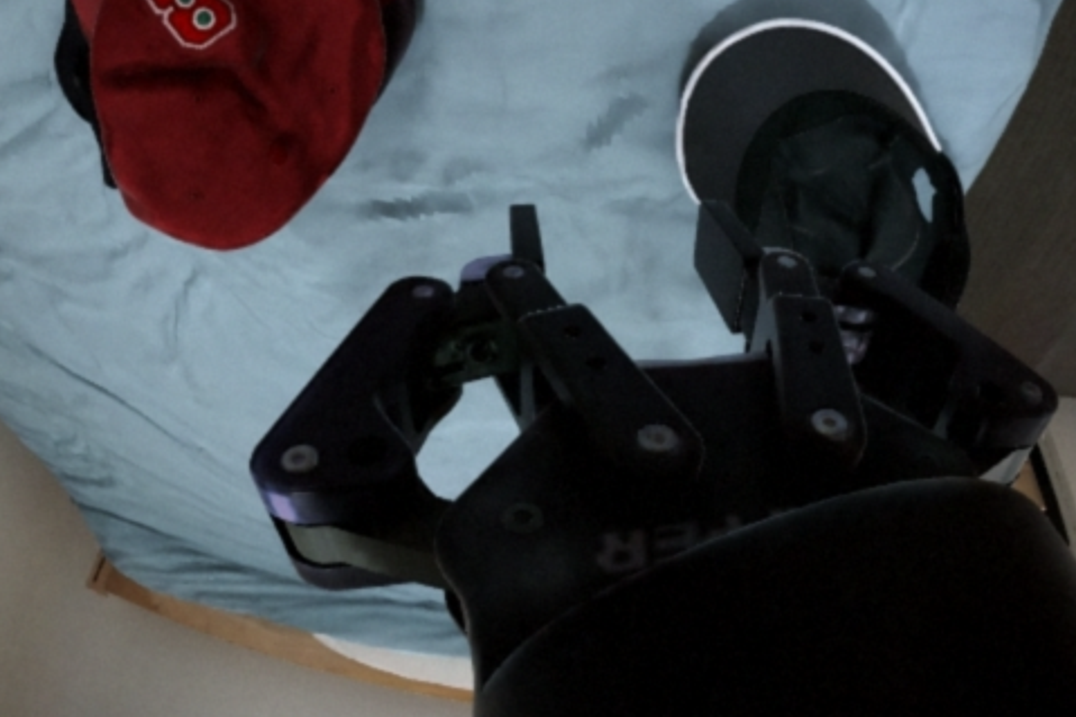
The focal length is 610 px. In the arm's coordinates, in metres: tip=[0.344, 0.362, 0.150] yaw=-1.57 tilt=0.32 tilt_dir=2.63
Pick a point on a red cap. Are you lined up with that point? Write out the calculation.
Red cap: pixel (185, 102)
Spot straight below the gripper: (613, 7)
Offset right in the picture ≈ -0.190 m
Offset up in the picture ≈ 0.003 m
Picture right, in the arm's axes = (cos(yaw), sin(yaw)) = (cos(-1.57), sin(-1.57)) = (0.001, -1.000)
Picture up, in the arm's axes = (-sin(yaw), cos(yaw)) = (1.000, 0.001)
Move = offset right × picture right + offset up × picture up = -0.190 × (0.001, -1.000) + 0.003 × (1.000, 0.001) = (0.003, 0.190) m
Goal = tip + move = (0.344, 0.362) + (0.003, 0.190) = (0.347, 0.552) m
Distance to move = √(0.003² + 0.190²) = 0.190 m
Lined up (within 0.02 m)? 0.190 ≥ 0.02, so no
